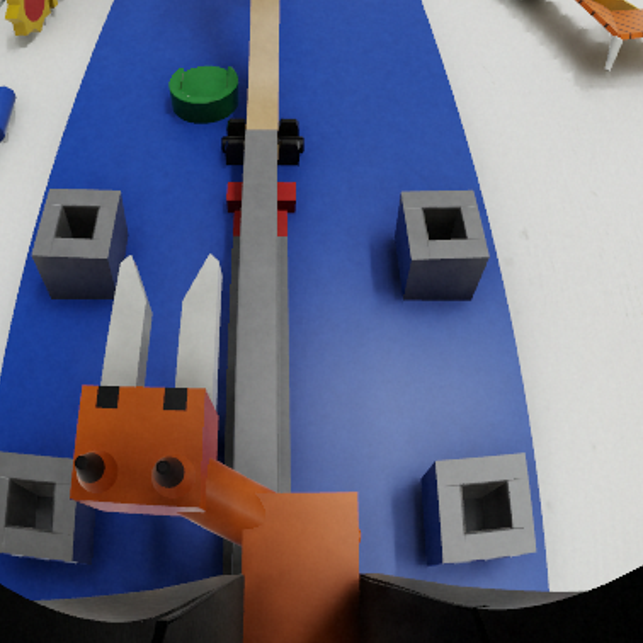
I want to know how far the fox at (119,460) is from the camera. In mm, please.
The fox at (119,460) sits about 86 mm away.
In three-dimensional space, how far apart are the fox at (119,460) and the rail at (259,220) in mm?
About 111 mm apart.
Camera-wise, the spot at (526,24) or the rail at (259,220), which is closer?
Should be the rail at (259,220).
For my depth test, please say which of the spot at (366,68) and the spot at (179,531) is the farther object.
The spot at (366,68), I'd say.
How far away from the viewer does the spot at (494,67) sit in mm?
Estimated at 289 mm.
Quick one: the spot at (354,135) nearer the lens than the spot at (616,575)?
no
